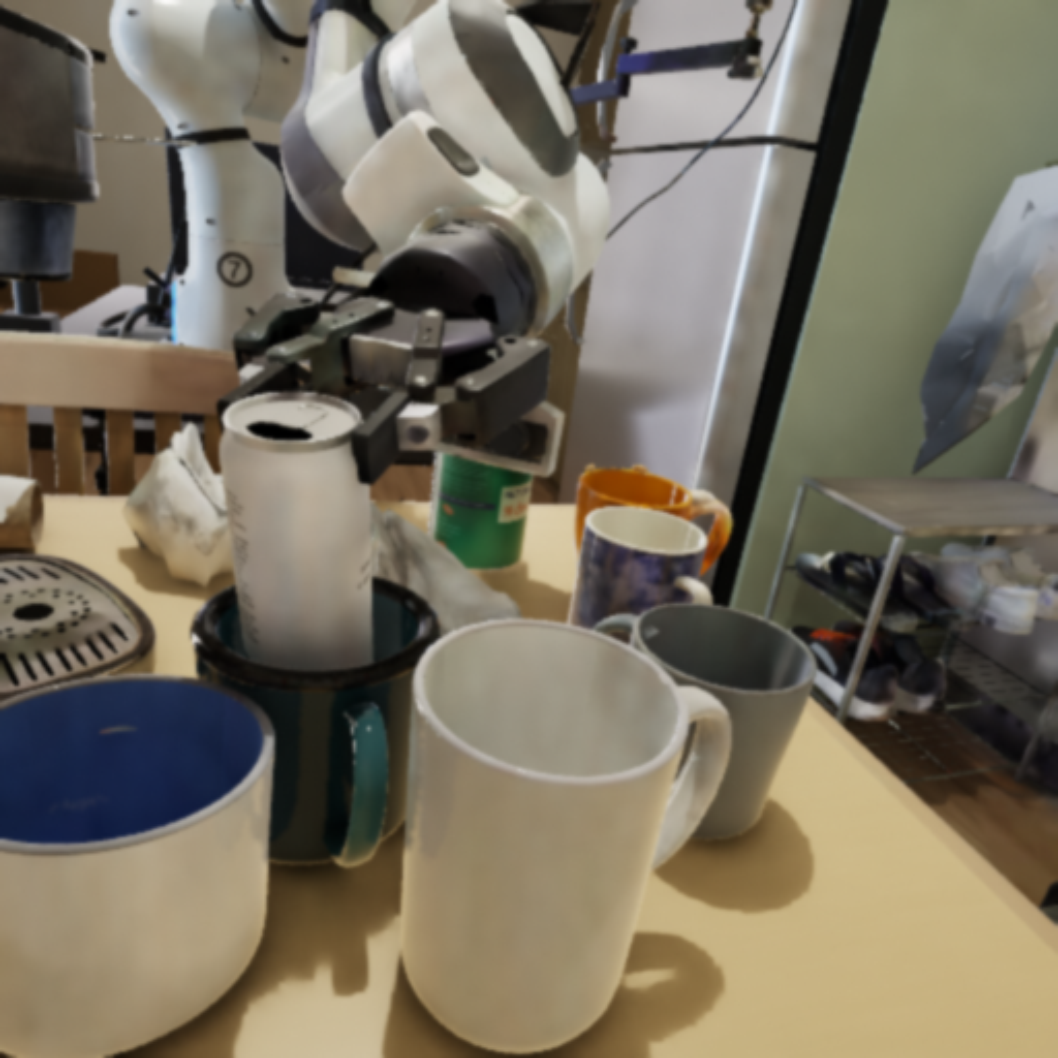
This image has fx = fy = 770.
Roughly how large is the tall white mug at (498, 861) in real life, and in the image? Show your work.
Real span ~ 14.1 cm
Opposite edges: (425, 1006), (612, 638)
Span in pixels = sqrt((612 - 425)**2 + (1006 - 638)**2) = 413 px
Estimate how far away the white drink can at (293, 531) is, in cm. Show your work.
Real span ~ 5.3 cm
Opposite edges: (229, 539), (369, 523)
Span in pixels = sqrt((369 - 229)**2 + (539 - 523)**2) = 141 px
Depth = focal length * real span / span in pixels = 770 * 5.3 / 141 = 28.9 cm
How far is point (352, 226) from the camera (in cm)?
48.8
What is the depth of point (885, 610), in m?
1.48
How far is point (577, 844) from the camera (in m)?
0.22
